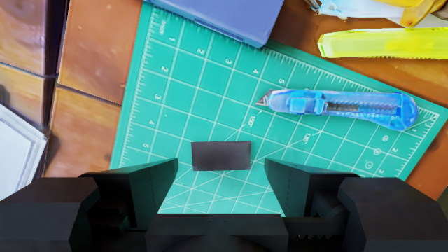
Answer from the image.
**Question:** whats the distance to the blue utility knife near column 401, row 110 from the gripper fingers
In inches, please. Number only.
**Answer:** 6.7

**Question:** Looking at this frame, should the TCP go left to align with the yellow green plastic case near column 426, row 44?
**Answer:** No.

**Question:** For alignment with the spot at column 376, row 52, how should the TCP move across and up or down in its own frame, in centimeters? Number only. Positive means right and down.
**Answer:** [+13.1, -9.5]

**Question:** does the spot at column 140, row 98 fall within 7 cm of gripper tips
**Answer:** No.

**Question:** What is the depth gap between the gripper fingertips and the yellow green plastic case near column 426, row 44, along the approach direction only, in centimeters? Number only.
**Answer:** 1.3

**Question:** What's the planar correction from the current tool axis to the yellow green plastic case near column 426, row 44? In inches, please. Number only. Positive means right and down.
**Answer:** [+6.7, -4.0]

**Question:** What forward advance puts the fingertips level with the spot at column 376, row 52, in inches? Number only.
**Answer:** 0.5

